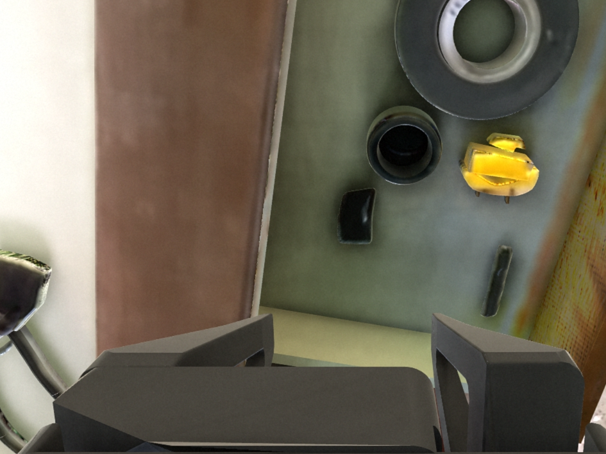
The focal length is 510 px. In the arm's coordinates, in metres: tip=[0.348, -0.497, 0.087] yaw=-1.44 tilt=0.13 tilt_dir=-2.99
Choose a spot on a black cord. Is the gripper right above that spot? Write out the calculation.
Black cord: at (16, 286)
Spot straight below the gripper: (360, 229)
Error right in the image: about -0.138 m
Error up in the image: about 0.000 m
Image right, in the arm's axes = (cos(yaw), sin(yaw)) = (cos(-1.44), sin(-1.44)) = (0.130, -0.991)
Image up, in the arm's axes = (-sin(yaw), cos(yaw)) = (0.991, 0.130)
Move = error right * image right + error up * image up = -0.138 * (0.130, -0.991) + 0.000 * (0.991, 0.130) = (-0.018, 0.137) m
Goal = tip + move = (0.348, -0.497) + (-0.018, 0.137) = (0.330, -0.360) m
Length of the move = sqrt((-0.018)^2 + 0.137^2) = 0.138 m
Lined up (within 0.02 m)? 0.138 >= 0.02, so no
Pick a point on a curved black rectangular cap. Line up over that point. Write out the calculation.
Curved black rectangular cap: at (353, 217)
Spot straight below the gripper: (360, 229)
Error right in the image: about -0.003 m
Error up in the image: about 0.005 m
Image right, in the arm's axes = (cos(yaw), sin(yaw)) = (cos(-1.44), sin(-1.44)) = (0.130, -0.991)
Image up, in the arm's axes = (-sin(yaw), cos(yaw)) = (0.991, 0.130)
Move = error right * image right + error up * image up = -0.003 * (0.130, -0.991) + 0.005 * (0.991, 0.130) = (0.005, 0.004) m
Goal = tip + move = (0.348, -0.497) + (0.005, 0.004) = (0.353, -0.493) m
Length of the move = sqrt(0.005^2 + 0.004^2) = 0.006 m
Lined up already (within 0.02 m)? 0.006 < 0.02, so yes
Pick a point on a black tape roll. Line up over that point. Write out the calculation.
Black tape roll: at (513, 84)
Spot straight below the gripper: (360, 229)
Error right in the image: about 0.068 m
Error up in the image: about 0.074 m
Image right, in the arm's axes = (cos(yaw), sin(yaw)) = (cos(-1.44), sin(-1.44)) = (0.130, -0.991)
Image up, in the arm's axes = (-sin(yaw), cos(yaw)) = (0.991, 0.130)
Move = error right * image right + error up * image up = 0.068 * (0.130, -0.991) + 0.074 * (0.991, 0.130) = (0.082, -0.058) m
Goal = tip + move = (0.348, -0.497) + (0.082, -0.058) = (0.430, -0.555) m
Length of the move = sqrt(0.082^2 + (-0.058)^2) = 0.100 m
Lined up already (within 0.02 m)? 0.100 >= 0.02, so no
